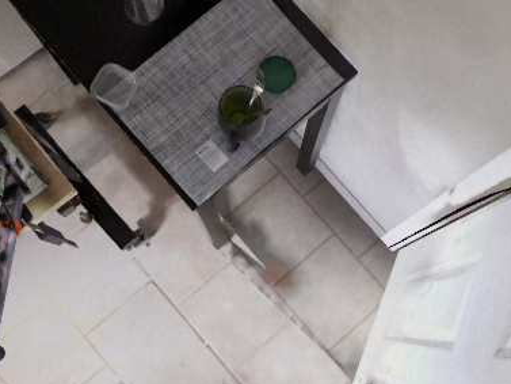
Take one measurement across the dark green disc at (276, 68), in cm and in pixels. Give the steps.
Actual size ≈ 9.0 cm
Opposite edges: (272, 55), (284, 92)
Size in pixels = √((284 - 272)² + (92 - 55)²) = 39 px
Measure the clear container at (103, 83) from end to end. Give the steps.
Actual size ≈ 9.2 cm
Opposite edges: (104, 104), (124, 67)
Size in pixels = √((124 - 104)² + (104 - 67)²) = 42 px
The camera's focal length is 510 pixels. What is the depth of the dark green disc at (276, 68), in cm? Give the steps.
Distance from the camera = focal length · actual size / size in pixels = 510 · 9.0 / 39 = 117.7 cm
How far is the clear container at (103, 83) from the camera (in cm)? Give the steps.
Distance from the camera = focal length · actual size / size in pixels = 510 · 9.2 / 42 = 111.7 cm
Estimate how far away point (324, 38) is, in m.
1.181
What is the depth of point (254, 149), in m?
1.139
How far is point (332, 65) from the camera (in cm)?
117.4
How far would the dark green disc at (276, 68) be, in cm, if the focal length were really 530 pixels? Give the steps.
Distance from the camera = focal length · actual size / size in pixels = 530 · 9.0 / 39 = 122.3 cm
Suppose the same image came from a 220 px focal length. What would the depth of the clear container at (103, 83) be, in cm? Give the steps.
Distance from the camera = focal length · actual size / size in pixels = 220 · 9.2 / 42 = 48.2 cm
